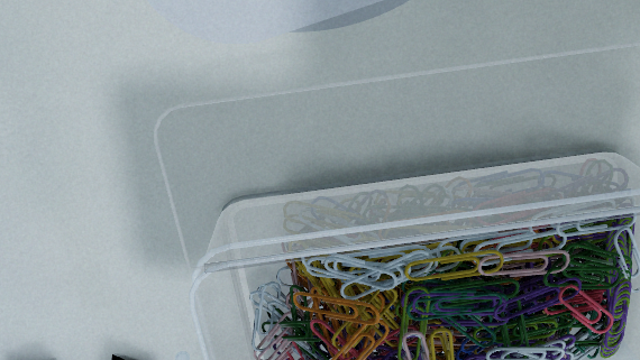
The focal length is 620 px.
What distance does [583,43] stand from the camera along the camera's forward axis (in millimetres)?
185

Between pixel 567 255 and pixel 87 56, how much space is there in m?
0.156

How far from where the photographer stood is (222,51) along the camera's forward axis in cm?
18.2

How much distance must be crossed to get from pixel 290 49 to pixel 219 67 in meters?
0.022

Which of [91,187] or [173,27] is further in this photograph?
[91,187]

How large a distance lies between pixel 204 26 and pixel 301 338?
10.8cm

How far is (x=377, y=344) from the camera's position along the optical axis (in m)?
0.195

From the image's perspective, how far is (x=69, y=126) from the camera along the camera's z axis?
191 mm

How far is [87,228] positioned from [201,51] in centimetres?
7.3

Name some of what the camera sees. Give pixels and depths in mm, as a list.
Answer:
- clear plastic box (358, 163): 150 mm

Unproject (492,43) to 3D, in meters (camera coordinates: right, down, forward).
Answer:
(0.052, -0.041, 0.184)

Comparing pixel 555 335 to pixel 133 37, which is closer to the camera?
pixel 133 37

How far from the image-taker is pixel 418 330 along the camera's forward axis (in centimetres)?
19.8

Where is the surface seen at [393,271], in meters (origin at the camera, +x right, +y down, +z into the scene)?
(0.023, 0.028, 0.189)

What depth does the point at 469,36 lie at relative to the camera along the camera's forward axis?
7.19 inches

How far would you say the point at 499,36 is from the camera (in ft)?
0.600

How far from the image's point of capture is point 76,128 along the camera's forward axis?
191 mm

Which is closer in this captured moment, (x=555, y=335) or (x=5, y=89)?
(x=5, y=89)
